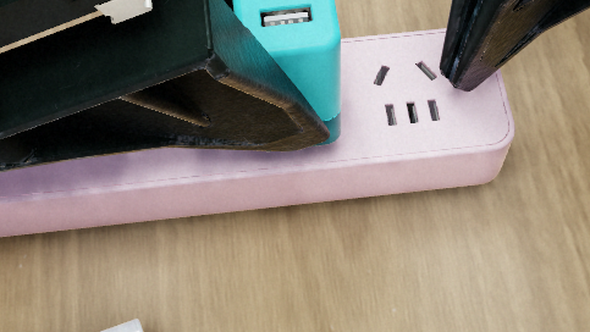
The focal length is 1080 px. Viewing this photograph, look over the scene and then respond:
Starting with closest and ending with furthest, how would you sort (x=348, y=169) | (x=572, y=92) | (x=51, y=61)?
1. (x=51, y=61)
2. (x=348, y=169)
3. (x=572, y=92)

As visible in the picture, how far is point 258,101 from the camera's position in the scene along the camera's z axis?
26.7cm

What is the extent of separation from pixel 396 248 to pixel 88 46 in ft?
0.416

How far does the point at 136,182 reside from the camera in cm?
30.3

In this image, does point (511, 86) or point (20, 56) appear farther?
point (511, 86)

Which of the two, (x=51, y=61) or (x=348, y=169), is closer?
(x=51, y=61)

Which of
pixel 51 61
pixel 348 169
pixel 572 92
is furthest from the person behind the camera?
pixel 572 92

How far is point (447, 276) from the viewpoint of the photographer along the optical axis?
315mm

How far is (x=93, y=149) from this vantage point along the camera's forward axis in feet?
0.859

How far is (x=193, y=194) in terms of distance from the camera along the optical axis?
30.9 cm

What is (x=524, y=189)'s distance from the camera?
330 mm

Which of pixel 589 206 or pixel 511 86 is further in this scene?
pixel 511 86

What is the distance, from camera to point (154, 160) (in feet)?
1.007

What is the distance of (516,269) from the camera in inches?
12.44

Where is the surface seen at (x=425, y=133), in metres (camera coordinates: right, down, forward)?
(0.038, -0.009, 0.310)

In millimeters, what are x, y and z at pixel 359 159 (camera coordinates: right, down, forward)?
(18, -2, 306)

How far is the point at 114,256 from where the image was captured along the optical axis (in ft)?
1.051

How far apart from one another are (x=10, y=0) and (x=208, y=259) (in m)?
0.128

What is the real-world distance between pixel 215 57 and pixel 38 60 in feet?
0.140

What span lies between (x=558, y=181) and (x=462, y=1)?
7.5 cm

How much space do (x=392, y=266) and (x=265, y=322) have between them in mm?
41

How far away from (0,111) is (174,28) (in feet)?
0.139

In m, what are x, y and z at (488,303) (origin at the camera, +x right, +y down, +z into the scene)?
(0.056, 0.040, 0.311)
